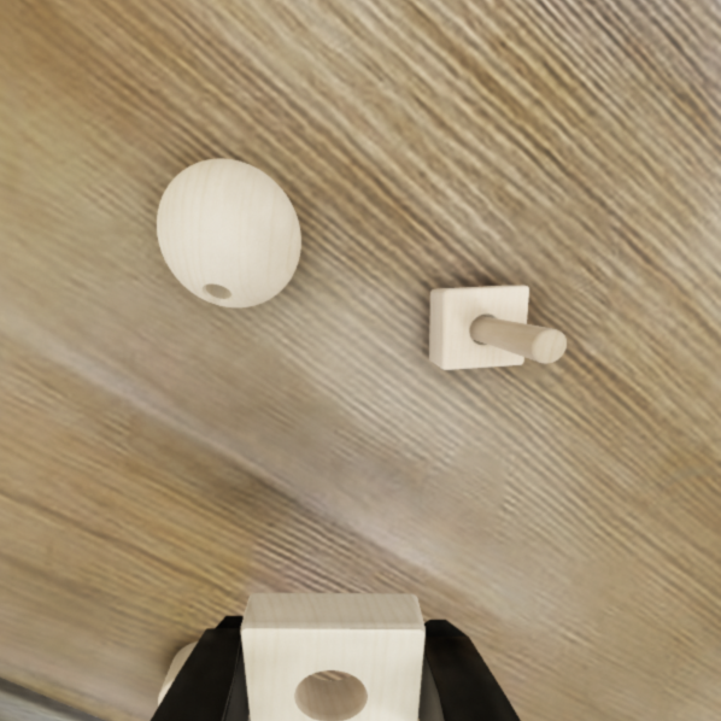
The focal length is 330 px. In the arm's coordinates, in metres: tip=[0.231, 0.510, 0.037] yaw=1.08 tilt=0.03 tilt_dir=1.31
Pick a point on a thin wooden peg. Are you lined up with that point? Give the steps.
Thin wooden peg: pixel (535, 349)
Where the gripper would land: (330, 502)
Error right in the image ≈ 0.051 m
Error up in the image ≈ 0.079 m
Image right, in the arm's axes = (cos(yaw), sin(yaw)) = (cos(1.08), sin(1.08)) = (0.471, 0.882)
Image up, in the arm's axes = (-sin(yaw), cos(yaw)) = (-0.882, 0.471)
Move = error right × image right + error up × image up = 0.051 × (0.471, 0.882) + 0.079 × (-0.882, 0.471) = (-0.046, 0.082) m
Target = tip + move = (0.231, 0.510) + (-0.046, 0.082) = (0.185, 0.592) m
Distance to move = √((-0.046)² + 0.082²) = 0.094 m
Lined up (within 0.02 m)? 0.094 ≥ 0.02, so no
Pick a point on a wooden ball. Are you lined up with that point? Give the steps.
Wooden ball: pixel (203, 220)
Where the gripper would land: (330, 502)
Error right in the image ≈ -0.031 m
Error up in the image ≈ 0.109 m
Image right, in the arm's axes = (cos(yaw), sin(yaw)) = (cos(1.08), sin(1.08)) = (0.471, 0.882)
Image up, in the arm's axes = (-sin(yaw), cos(yaw)) = (-0.882, 0.471)
Move = error right × image right + error up × image up = -0.031 × (0.471, 0.882) + 0.109 × (-0.882, 0.471) = (-0.111, 0.024) m
Target = tip + move = (0.231, 0.510) + (-0.111, 0.024) = (0.120, 0.534) m
Distance to move = √((-0.111)² + 0.024²) = 0.114 m
Lined up (within 0.02 m)? 0.114 ≥ 0.02, so no
